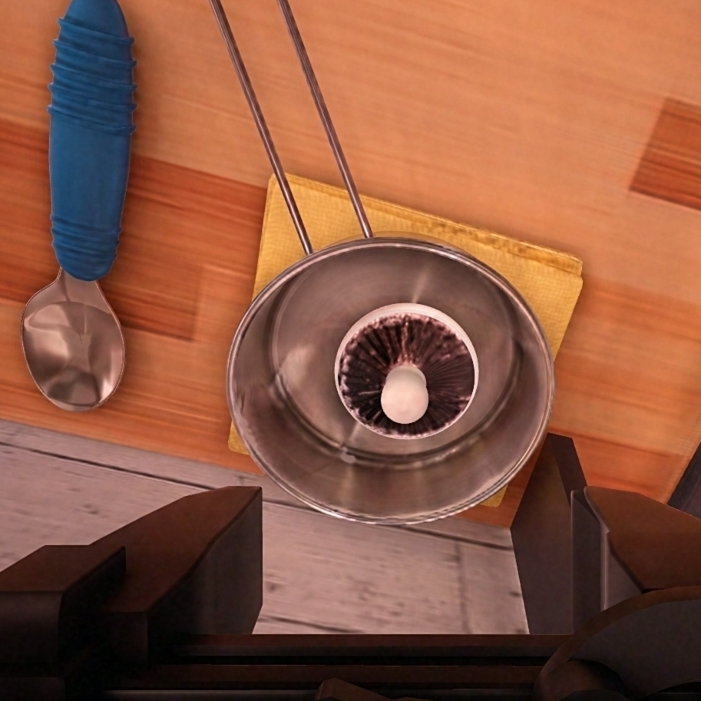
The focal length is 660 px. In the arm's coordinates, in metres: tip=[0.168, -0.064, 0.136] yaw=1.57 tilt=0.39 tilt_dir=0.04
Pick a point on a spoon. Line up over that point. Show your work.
Spoon: pixel (87, 346)
Going straight down, the gripper lands at: (411, 321)
Error right in the image ≈ -0.114 m
Error up in the image ≈ -0.021 m
Image right, in the arm's axes = (cos(yaw), sin(yaw)) = (cos(1.57), sin(1.57)) = (0.001, 1.000)
Image up, in the arm's axes = (-sin(yaw), cos(yaw)) = (-1.000, 0.001)
Move = error right × image right + error up × image up = -0.114 × (0.001, 1.000) + (-0.021) × (-1.000, 0.001) = (0.021, -0.114) m
Target = tip + move = (0.168, -0.064) + (0.021, -0.114) = (0.189, -0.178) m
Distance to move = √(0.021² + (-0.114)²) = 0.116 m
Lined up to begin with (within 0.02 m)? 0.116 ≥ 0.02, so no
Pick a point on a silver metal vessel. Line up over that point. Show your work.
Silver metal vessel: pixel (414, 477)
Going straight down, the gripper lands at: (411, 321)
Error right in the image ≈ 0.001 m
Error up in the image ≈ -0.067 m
Image right, in the arm's axes = (cos(yaw), sin(yaw)) = (cos(1.57), sin(1.57)) = (0.001, 1.000)
Image up, in the arm's axes = (-sin(yaw), cos(yaw)) = (-1.000, 0.001)
Move = error right × image right + error up × image up = 0.001 × (0.001, 1.000) + (-0.067) × (-1.000, 0.001) = (0.067, 0.001) m
Target = tip + move = (0.168, -0.064) + (0.067, 0.001) = (0.235, -0.063) m
Distance to move = √(0.067² + 0.001²) = 0.067 m
Lined up to begin with (within 0.02 m)? 0.067 ≥ 0.02, so no
